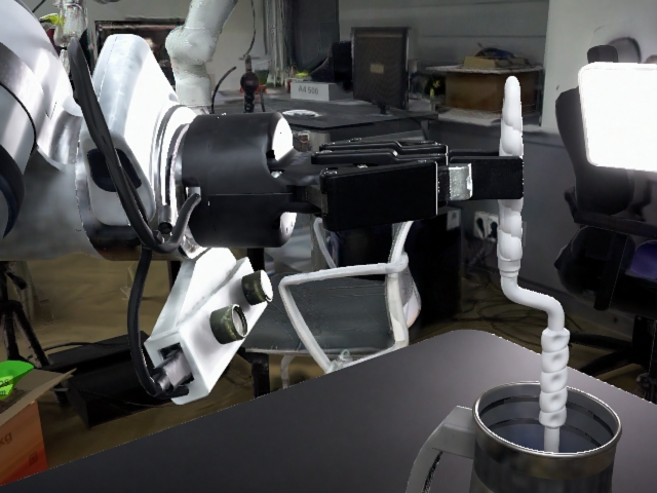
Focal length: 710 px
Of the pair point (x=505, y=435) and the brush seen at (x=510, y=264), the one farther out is point (x=505, y=435).
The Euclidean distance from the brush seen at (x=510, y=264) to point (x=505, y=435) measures 5.3 inches.
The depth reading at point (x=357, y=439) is 31.8 inches.
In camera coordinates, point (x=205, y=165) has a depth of 14.3 inches.
